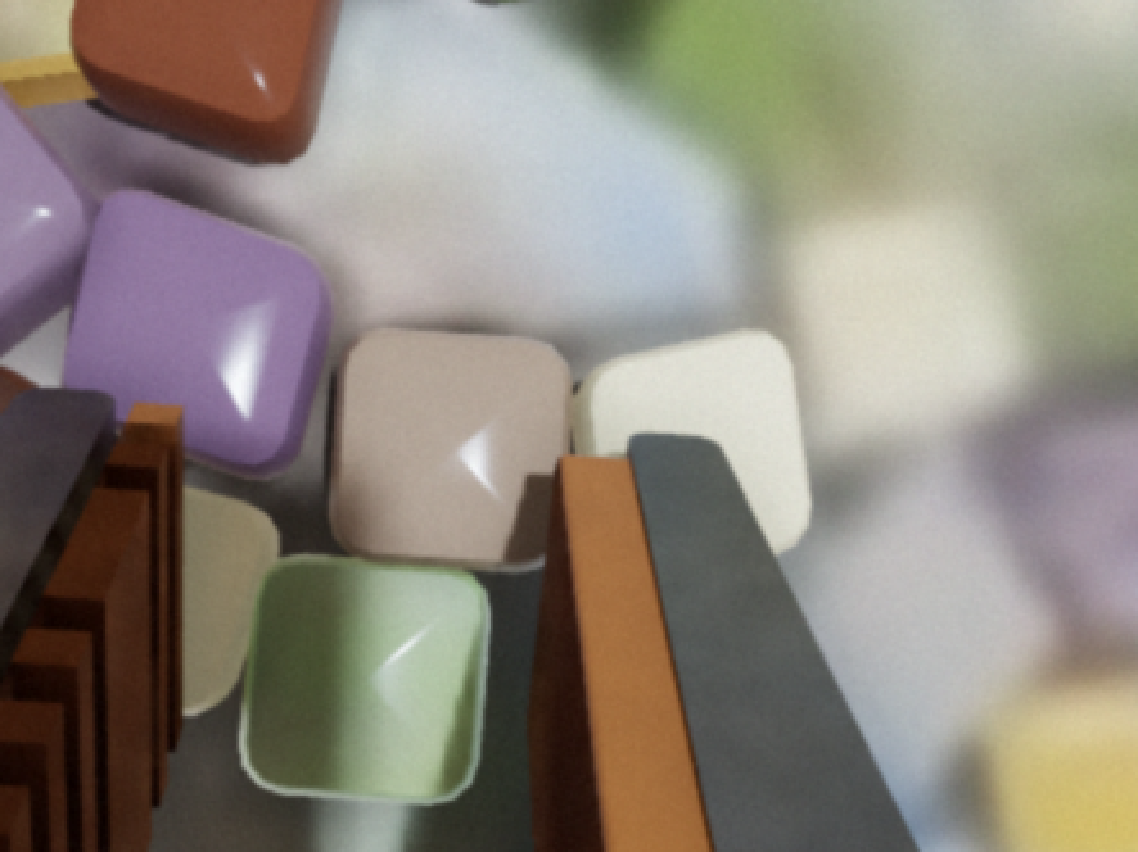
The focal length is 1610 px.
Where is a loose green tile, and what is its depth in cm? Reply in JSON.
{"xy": [360, 699], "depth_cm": 7.3}
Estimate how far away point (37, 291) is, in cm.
7.6
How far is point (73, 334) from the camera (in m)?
0.07
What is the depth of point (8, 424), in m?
0.07
